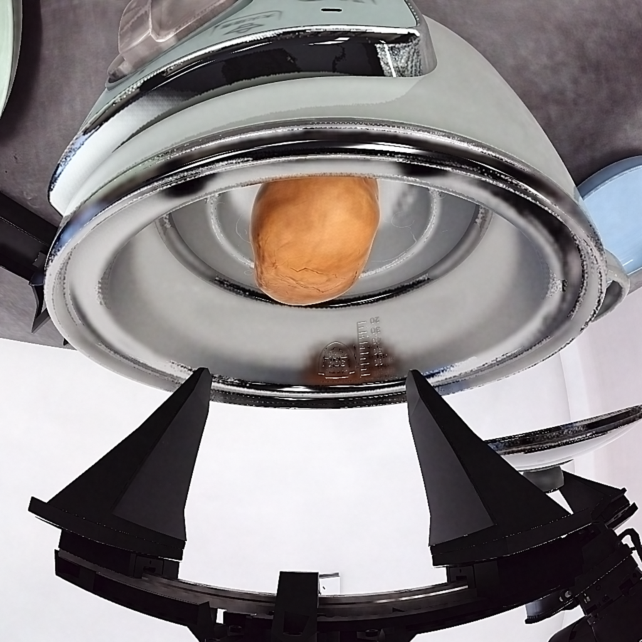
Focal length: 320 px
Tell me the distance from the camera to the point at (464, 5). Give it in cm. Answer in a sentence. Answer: The point at (464, 5) appears at a camera distance of 8.4 centimeters.
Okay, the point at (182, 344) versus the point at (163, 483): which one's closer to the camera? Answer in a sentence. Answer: For the point at (182, 344) versus the point at (163, 483), closer to the camera is the point at (163, 483).
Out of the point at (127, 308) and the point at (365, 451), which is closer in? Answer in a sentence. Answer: Depth-wise, of the point at (127, 308) and the point at (365, 451), the nearer is the point at (127, 308).
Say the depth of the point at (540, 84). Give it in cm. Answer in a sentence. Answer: From the viewpoint of this photo, the point at (540, 84) is 11.5 centimeters away.
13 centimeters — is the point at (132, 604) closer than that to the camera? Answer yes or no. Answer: yes
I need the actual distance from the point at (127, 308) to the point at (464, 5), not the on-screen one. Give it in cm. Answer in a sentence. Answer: The direct distance between the point at (127, 308) and the point at (464, 5) works out to 22.3 centimeters.
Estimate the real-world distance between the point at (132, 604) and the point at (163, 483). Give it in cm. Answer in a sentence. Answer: Taking depth into account, the point at (132, 604) and the point at (163, 483) are 4.6 centimeters apart.
